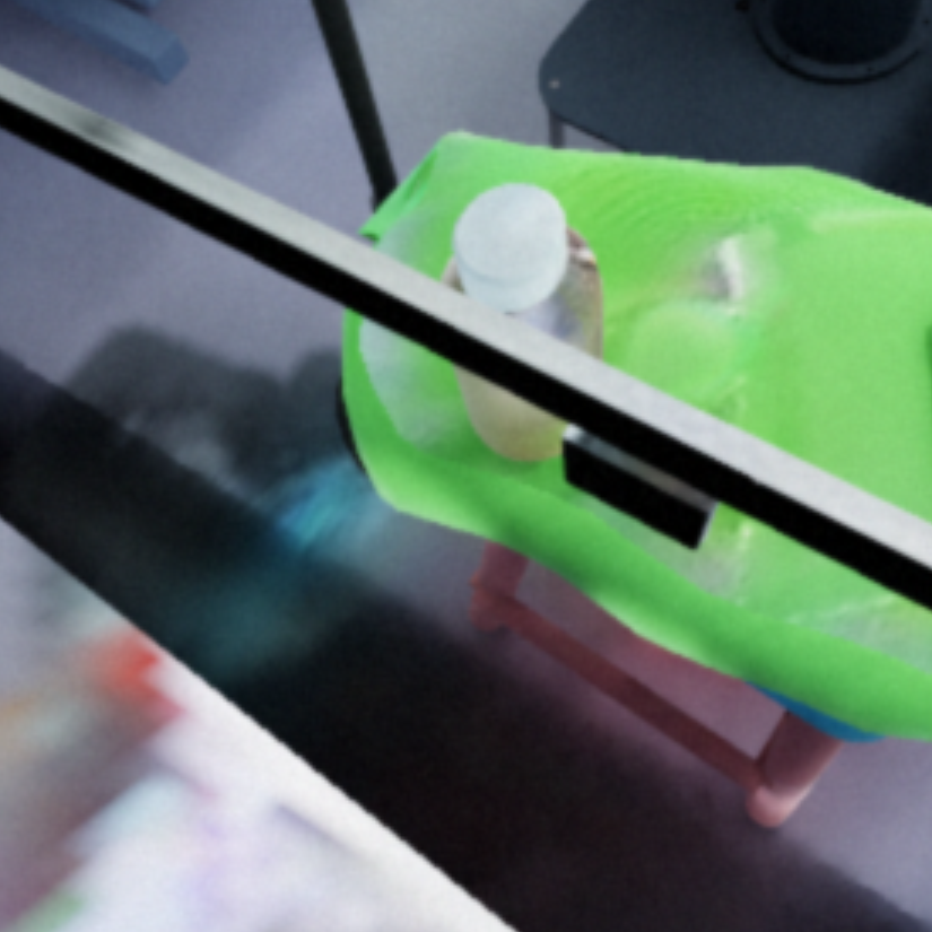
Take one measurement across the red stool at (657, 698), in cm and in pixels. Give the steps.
Real size ≈ 36.0 cm
Edges: (474, 592), (809, 786)
Apparent size = √((809 − 474)² + (786 − 592)²) = 387 px
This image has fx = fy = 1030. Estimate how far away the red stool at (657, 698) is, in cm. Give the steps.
Depth = focal length × real size ÷ apparent size = 1030 × 36.0 ÷ 387 = 95.8 cm
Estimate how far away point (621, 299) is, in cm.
59.3
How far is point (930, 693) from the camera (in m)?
0.514
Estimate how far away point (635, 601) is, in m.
0.581
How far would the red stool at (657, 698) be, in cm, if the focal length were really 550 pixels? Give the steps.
Depth = focal length × real size ÷ apparent size = 550 × 36.0 ÷ 387 = 51.2 cm
